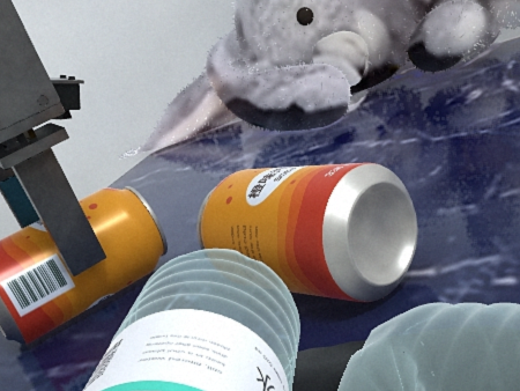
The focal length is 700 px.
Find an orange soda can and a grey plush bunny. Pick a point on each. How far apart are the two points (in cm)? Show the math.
Orange soda can: pixel (376, 226), depth ≈ 33.5 cm
Grey plush bunny: pixel (317, 51), depth ≈ 72.4 cm
Gap across the image ≈ 19.0 cm
Depth gap = 72.4 - 33.5 = 38.9 cm
Distance = √(gap across the image² + depth gap²) = √(19.0² + 38.9²) = 43.3 cm
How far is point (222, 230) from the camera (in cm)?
36.3
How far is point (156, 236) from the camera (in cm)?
46.8
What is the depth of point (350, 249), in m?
0.318
